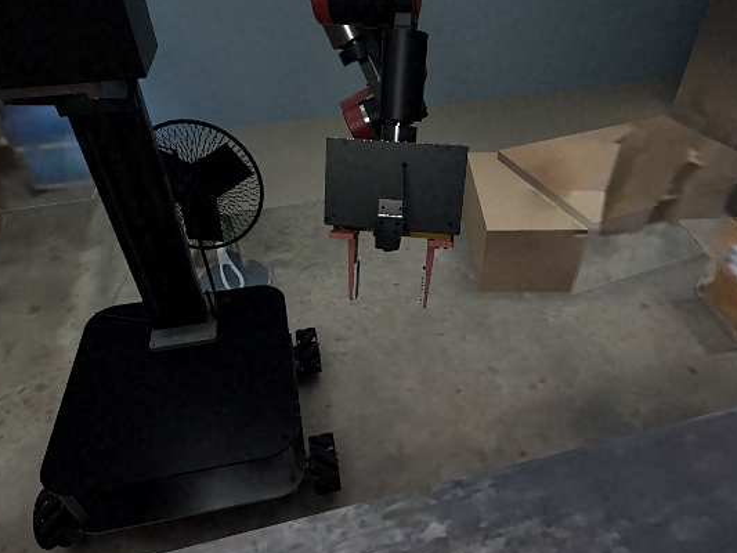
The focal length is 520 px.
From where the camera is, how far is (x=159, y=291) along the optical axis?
1356 millimetres

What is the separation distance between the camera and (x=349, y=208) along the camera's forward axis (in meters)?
0.534

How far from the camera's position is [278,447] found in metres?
1.151

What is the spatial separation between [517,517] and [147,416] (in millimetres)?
960

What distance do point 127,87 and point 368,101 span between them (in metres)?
0.499

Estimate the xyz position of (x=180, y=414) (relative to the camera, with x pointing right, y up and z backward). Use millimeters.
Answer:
(-440, -322, -1226)

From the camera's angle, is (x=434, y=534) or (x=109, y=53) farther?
(x=109, y=53)

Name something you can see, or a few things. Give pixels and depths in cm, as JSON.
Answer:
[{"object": "black floor fan", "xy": [208, 183], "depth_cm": 175.0}]

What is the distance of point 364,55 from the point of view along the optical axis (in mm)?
729

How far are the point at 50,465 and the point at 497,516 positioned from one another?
1022 millimetres

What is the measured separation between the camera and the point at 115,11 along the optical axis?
2.350 ft

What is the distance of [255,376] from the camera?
130.7 cm

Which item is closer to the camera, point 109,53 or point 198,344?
point 109,53

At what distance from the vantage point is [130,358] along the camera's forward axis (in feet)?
4.478

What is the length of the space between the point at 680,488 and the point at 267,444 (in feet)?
2.735

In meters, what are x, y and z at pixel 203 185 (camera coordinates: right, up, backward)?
(-0.538, 0.296, -1.724)

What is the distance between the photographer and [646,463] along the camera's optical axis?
0.582 meters

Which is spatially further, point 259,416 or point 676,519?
point 259,416
